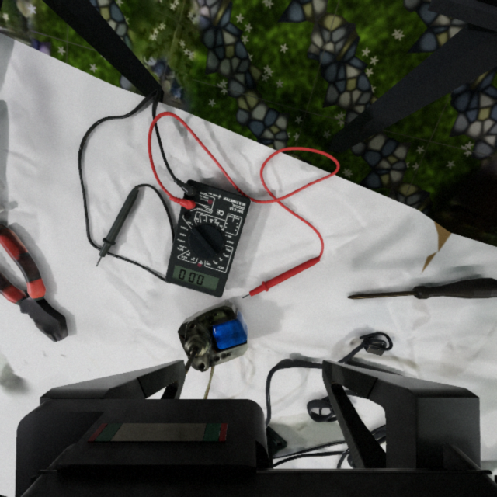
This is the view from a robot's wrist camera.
Determine whether the blue coil motor at (210, 321) is narrower than 6 centimeters. Write 1 for yes and 0 for no.
0

Estimate the real-world distance between the black cable at (278, 366) and the black test probe at (109, 240). Round it.
26 centimeters

What's the camera depth reading for the black cable at (278, 366)? Round it.
26 centimeters

Where along the depth axis is the black digital multimeter at (215, 232), counting from the camera? Round it.
22 centimeters

Who's farther from the camera here, the red handled pliers at (52, 324) or the black handled screwdriver at (481, 290)?
the red handled pliers

